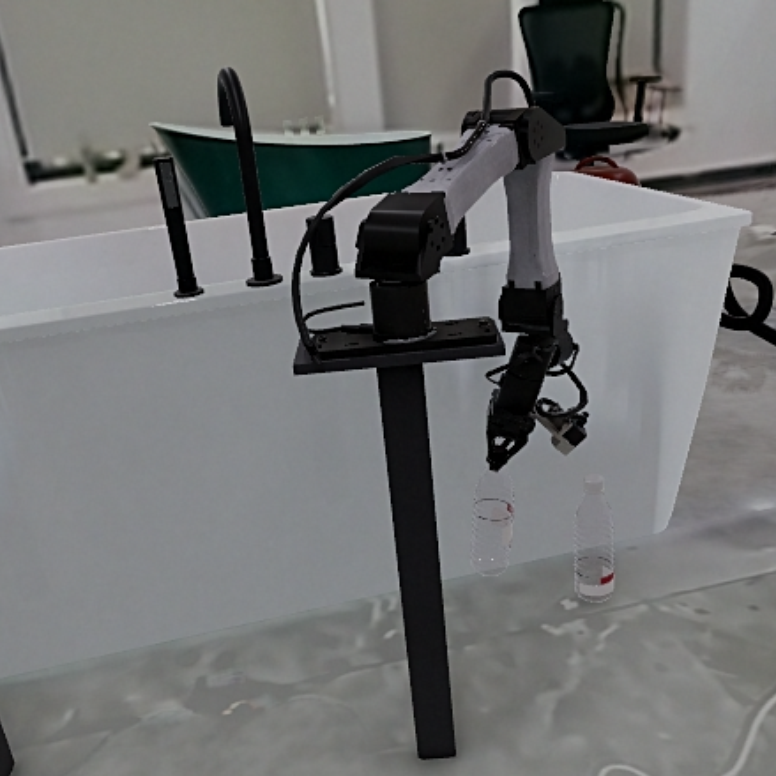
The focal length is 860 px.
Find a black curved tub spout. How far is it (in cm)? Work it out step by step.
Location: (228, 89)
Edges: (229, 67), (265, 286)
Size in pixels = sqrt((265 - 229)^2 + (286 - 67)^2) = 222 px
Real size: about 30.8 cm
Distance = focal length * real size / size in pixels = 860 * 30.8 / 222 = 119.3 cm
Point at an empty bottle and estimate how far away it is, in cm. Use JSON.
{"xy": [494, 541], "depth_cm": 134.8}
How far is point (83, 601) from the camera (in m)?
1.386
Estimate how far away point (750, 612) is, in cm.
136.1
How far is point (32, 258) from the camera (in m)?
1.846
